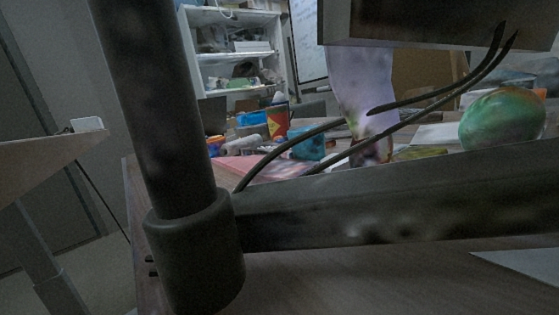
1. depth of the point at 105,47
[centimeters]
8.2
2. Along the viewing direction, how far away is the point at 248,146, in centimeters?
50.5
3. Let me know the depth of the point at 391,227. [centimeters]
10.7
4. Can you tell me which is farther away, the point at 145,306 or the point at 528,178?
point at 145,306
5. What's the camera's distance to the point at 486,61, in centimeters?
19.7
